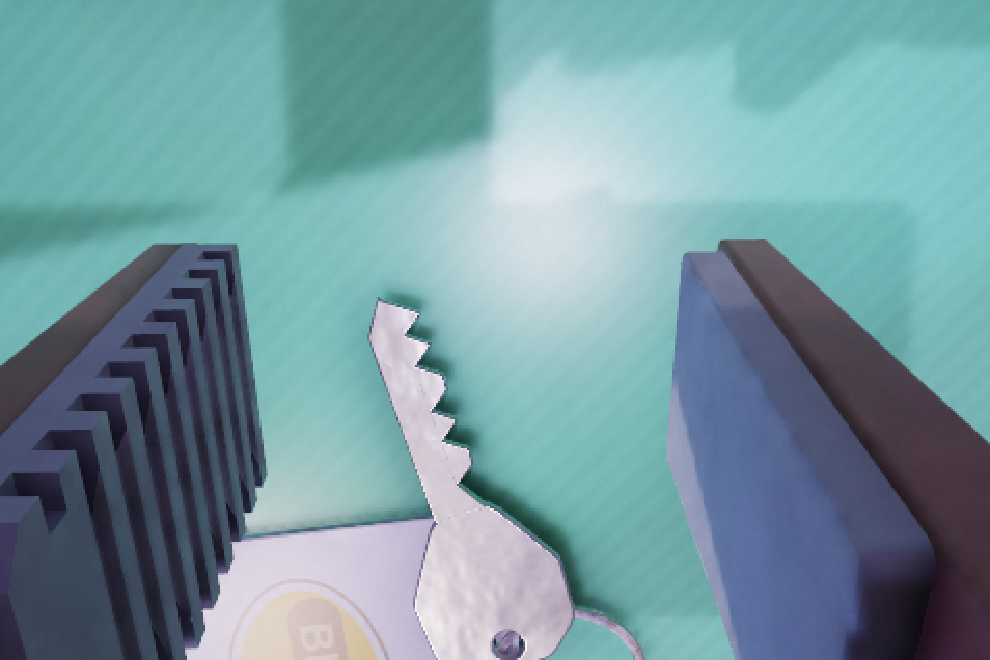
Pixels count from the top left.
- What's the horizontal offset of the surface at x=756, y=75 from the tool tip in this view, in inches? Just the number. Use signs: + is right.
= 1.6
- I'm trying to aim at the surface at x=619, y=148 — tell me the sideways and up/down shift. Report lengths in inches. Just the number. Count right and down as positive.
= [0.8, -0.1]
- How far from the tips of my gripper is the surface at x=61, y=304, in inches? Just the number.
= 3.5
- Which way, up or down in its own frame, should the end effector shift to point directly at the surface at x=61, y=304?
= down
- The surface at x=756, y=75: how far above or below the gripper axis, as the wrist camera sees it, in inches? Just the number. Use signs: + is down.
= -0.5
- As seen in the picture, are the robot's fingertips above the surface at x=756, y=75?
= no
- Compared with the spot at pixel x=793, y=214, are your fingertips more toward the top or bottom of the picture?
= bottom
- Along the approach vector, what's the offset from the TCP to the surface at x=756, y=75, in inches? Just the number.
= 2.8
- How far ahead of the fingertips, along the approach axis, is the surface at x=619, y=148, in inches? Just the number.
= 2.7
